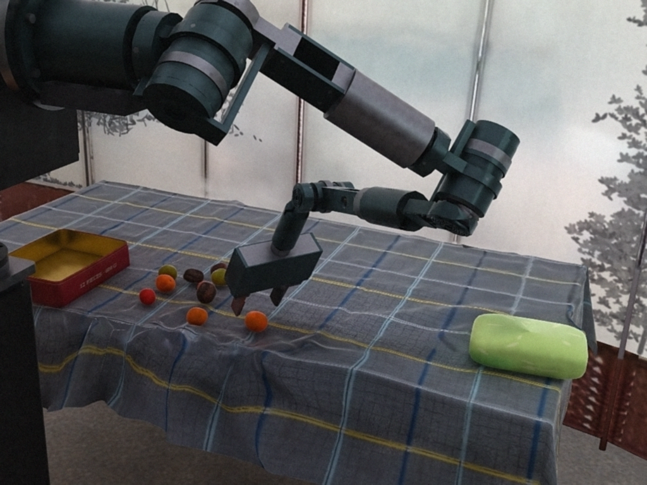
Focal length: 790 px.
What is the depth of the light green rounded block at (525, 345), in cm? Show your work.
True span ≈ 19.6 cm
Endpoints: (470, 336), (588, 356)
Span in the image = √((588 - 470)² + (356 - 336)²) = 120 px
Distance from the camera = focal length × true span / span in the image = 790 × 19.6 / 120 = 129.0 cm
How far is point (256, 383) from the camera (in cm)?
136.5
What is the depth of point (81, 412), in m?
2.24
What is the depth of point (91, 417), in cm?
221.5
